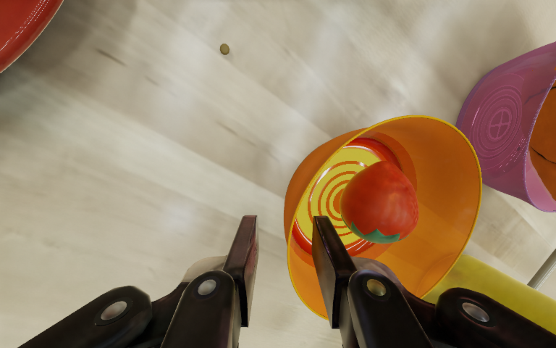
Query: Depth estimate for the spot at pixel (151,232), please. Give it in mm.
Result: 116 millimetres
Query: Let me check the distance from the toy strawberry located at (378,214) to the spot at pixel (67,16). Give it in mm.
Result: 172 millimetres
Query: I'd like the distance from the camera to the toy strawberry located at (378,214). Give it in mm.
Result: 101 millimetres
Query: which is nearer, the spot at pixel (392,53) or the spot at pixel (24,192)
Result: The spot at pixel (24,192)
